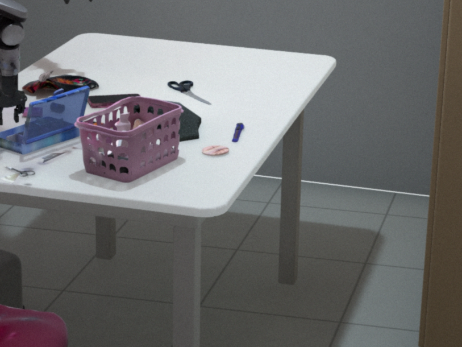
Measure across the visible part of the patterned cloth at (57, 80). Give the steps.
Actual span ≈ 17.9 cm
Edge pixels: (31, 81), (93, 80)
Apparent span = √((93 - 31)² + (81 - 80)²) = 62 px
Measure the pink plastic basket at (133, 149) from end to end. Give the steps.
Actual span ≈ 25.4 cm
Edge pixels: (83, 158), (178, 118)
Apparent span = √((178 - 83)² + (158 - 118)²) = 103 px
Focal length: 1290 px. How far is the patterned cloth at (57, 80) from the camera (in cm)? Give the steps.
Distance = focal length × actual span / apparent span = 1290 × 17.9 / 62 = 372.4 cm
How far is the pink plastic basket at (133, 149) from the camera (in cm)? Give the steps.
Distance = focal length × actual span / apparent span = 1290 × 25.4 / 103 = 318.1 cm
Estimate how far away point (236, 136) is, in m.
3.370
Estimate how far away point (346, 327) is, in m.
4.023
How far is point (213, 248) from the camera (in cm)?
455.3
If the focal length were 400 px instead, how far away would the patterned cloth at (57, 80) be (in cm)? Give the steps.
Distance = focal length × actual span / apparent span = 400 × 17.9 / 62 = 115.5 cm
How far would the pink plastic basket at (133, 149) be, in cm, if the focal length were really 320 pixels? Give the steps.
Distance = focal length × actual span / apparent span = 320 × 25.4 / 103 = 78.9 cm
